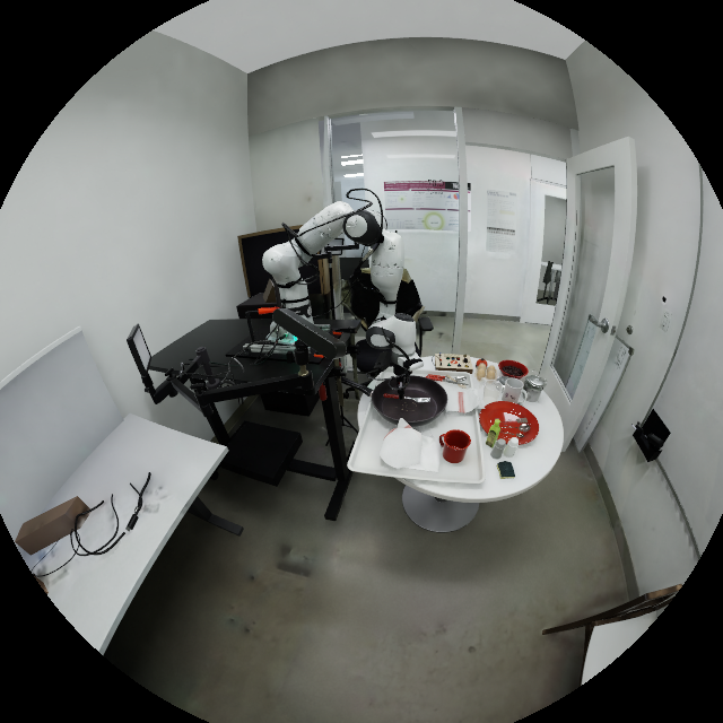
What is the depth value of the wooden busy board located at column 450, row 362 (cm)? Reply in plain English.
Approximately 135cm.
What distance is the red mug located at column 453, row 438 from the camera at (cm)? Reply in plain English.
About 86cm.
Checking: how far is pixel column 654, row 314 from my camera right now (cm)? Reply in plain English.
I'd estimate 84cm.
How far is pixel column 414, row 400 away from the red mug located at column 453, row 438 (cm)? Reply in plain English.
That's roughly 30cm.
